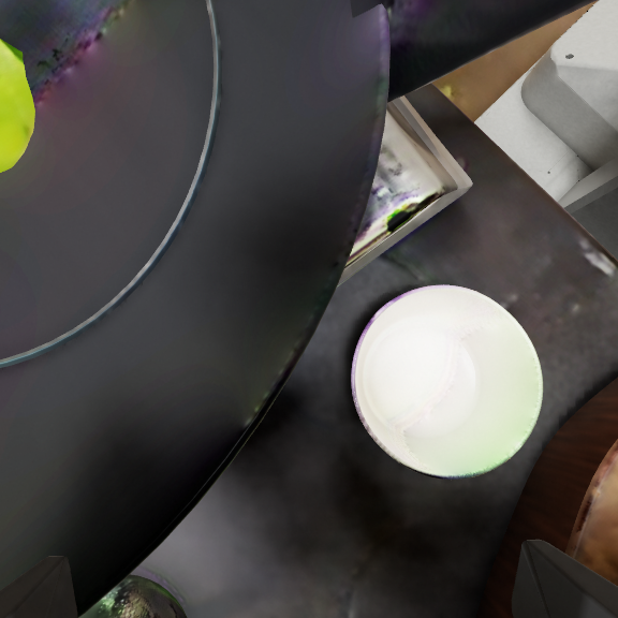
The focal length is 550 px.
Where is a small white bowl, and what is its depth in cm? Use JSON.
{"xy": [439, 358], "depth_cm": 37.0}
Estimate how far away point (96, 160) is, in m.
0.241
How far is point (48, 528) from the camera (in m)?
0.154
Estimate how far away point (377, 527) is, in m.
0.362
